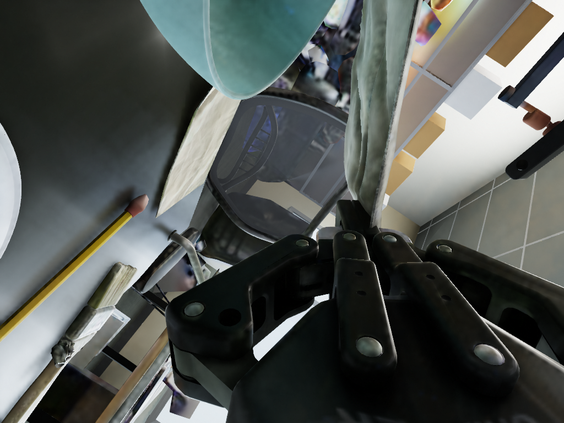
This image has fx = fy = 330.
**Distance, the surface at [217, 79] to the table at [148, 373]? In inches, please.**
16.7 inches

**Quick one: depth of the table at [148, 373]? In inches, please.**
16.7 inches

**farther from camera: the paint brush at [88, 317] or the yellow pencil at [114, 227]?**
the paint brush

